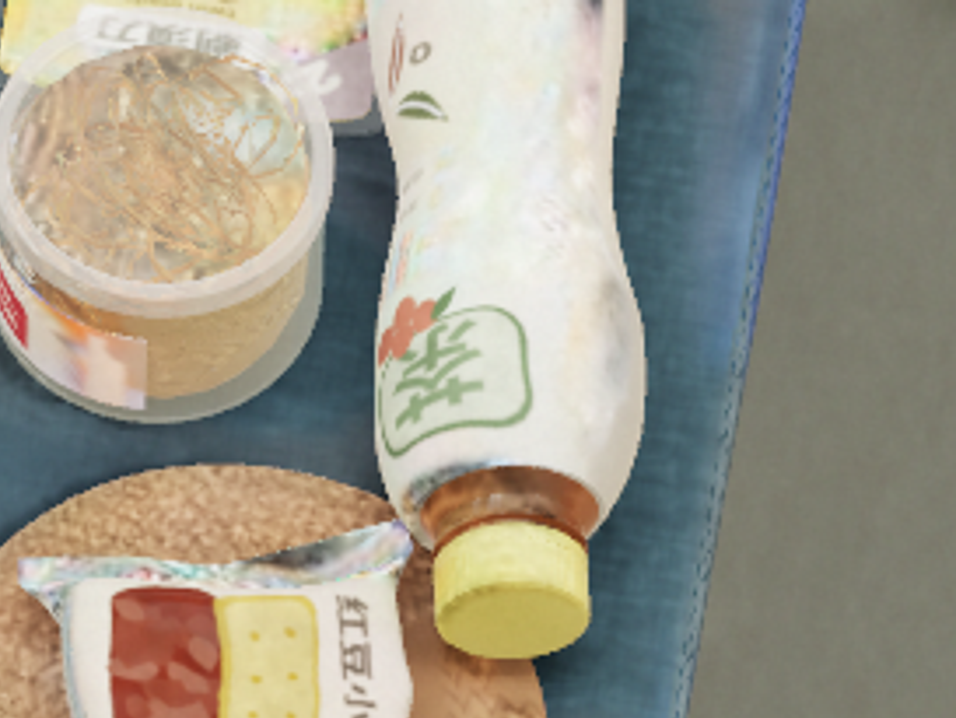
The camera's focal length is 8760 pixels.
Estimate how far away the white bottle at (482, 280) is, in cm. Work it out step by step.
Actual size: about 6.0 cm
Endpoints: (385, 282), (626, 278)
Size in the image = sqrt((626 - 385)^2 + (282 - 278)^2) = 241 px
Distance = focal length * actual size / size in the image = 8760 * 6.0 / 241 = 218.1 cm
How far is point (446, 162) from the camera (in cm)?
218.6
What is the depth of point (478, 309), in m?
2.156
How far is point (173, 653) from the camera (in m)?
2.141
